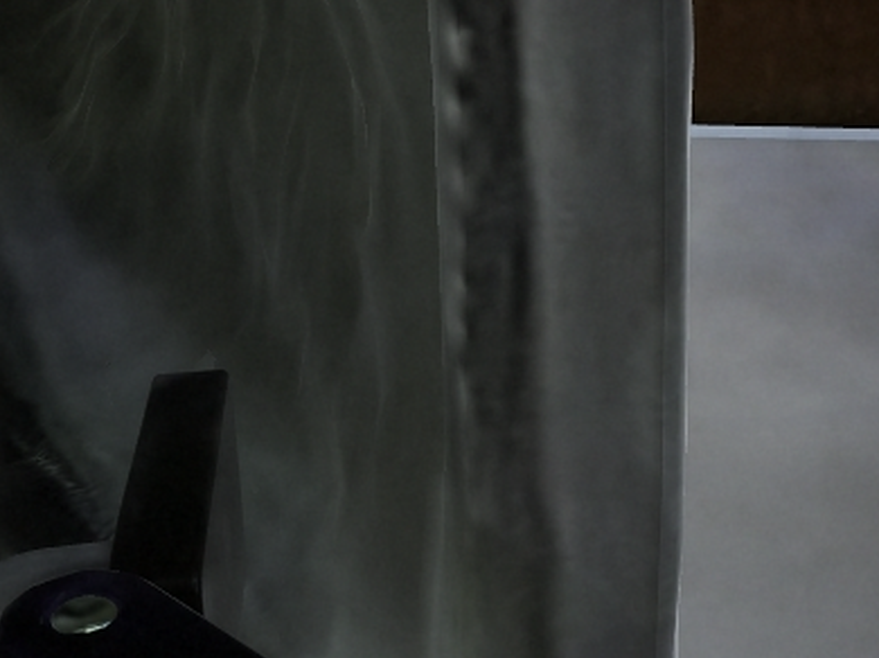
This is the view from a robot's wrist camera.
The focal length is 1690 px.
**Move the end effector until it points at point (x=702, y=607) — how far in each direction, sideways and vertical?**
right: 2.8 inches, down: 8.0 inches

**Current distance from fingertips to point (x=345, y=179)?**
7.3 inches

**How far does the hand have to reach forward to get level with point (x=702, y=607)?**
10.5 inches

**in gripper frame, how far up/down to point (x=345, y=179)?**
down: 1.5 inches

